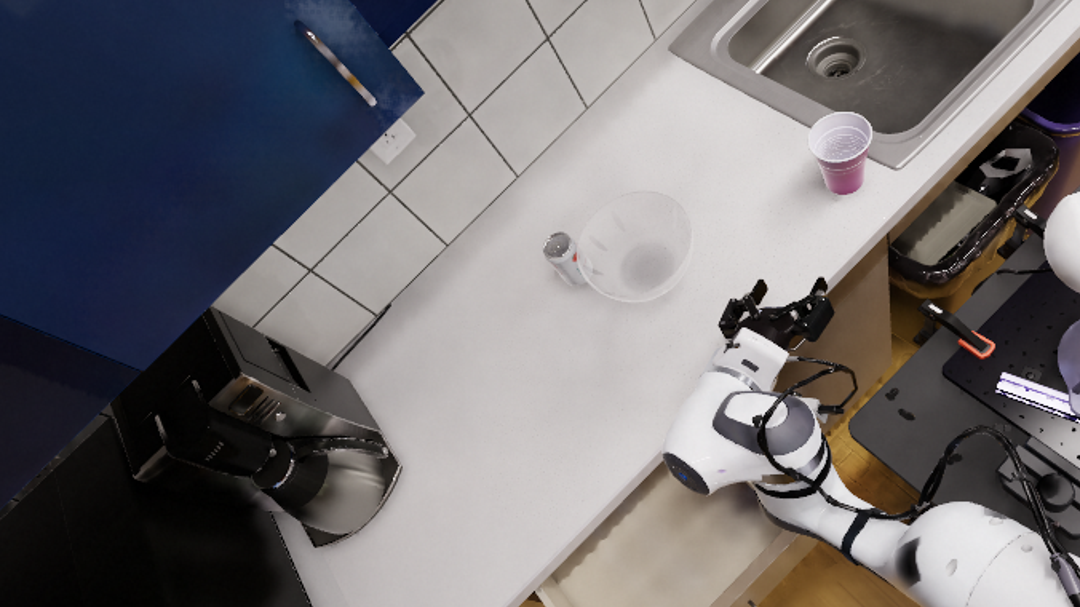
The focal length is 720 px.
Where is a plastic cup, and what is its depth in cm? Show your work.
Pixel: (842, 173)
Edges: (830, 190), (844, 111)
Span in pixels = √((844 - 830)² + (190 - 111)²) = 80 px
Physical span ≈ 12.8 cm
Distance = focal length · physical span / span in pixels = 720 · 12.8 / 80 = 115.2 cm
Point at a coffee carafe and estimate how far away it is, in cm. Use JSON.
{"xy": [312, 480], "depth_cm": 113.3}
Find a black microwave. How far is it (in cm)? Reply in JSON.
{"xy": [127, 575], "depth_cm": 98.1}
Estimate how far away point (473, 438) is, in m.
1.241
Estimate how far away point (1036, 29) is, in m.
1.150
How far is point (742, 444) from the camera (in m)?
0.793
